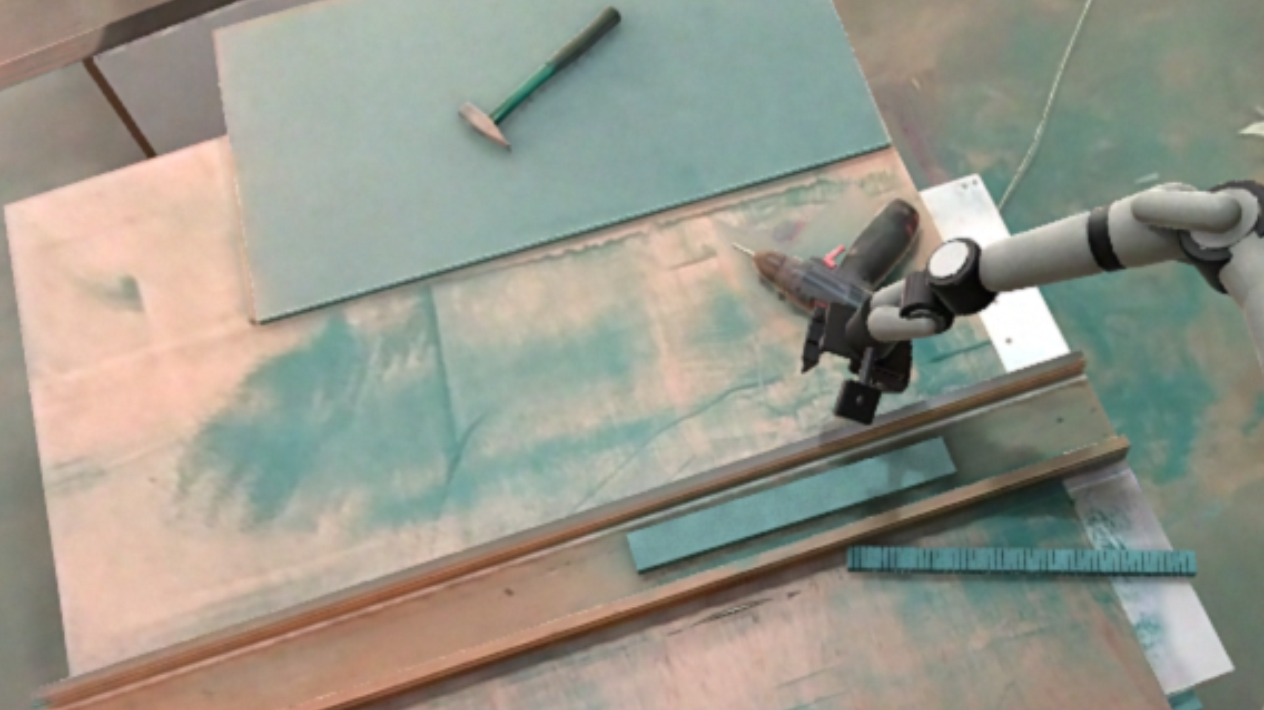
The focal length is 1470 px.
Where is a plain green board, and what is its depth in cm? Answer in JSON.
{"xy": [808, 495], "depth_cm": 176.2}
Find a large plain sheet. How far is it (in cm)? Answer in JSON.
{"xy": [390, 194], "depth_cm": 205.1}
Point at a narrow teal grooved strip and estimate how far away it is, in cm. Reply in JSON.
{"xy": [971, 564], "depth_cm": 171.7}
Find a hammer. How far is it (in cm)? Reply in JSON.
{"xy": [564, 56], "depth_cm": 209.7}
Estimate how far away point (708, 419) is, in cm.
185.8
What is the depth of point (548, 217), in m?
2.00
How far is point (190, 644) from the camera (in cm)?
176.6
